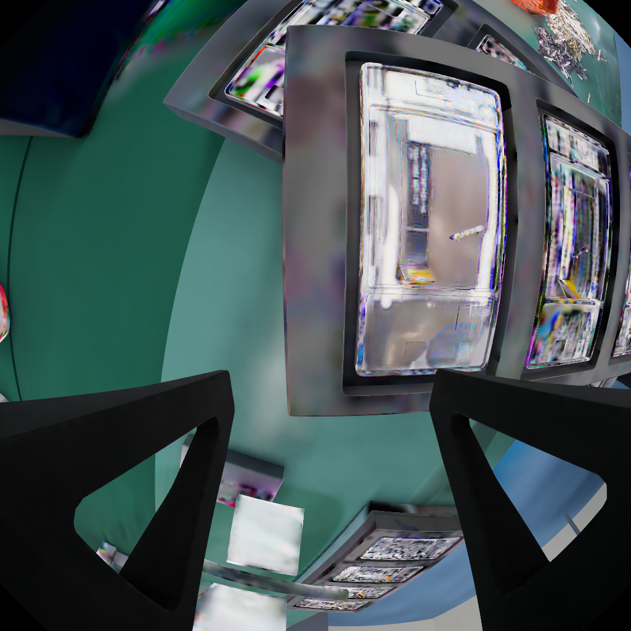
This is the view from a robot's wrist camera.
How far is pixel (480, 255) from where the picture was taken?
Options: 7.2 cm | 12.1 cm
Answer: 12.1 cm
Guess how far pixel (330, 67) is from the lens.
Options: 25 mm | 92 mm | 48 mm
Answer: 92 mm
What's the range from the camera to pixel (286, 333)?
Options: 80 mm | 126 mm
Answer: 126 mm
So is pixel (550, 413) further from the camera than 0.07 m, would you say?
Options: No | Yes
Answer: No
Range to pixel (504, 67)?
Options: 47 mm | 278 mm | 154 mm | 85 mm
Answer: 85 mm
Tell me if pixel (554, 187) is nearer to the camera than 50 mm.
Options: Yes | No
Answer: No
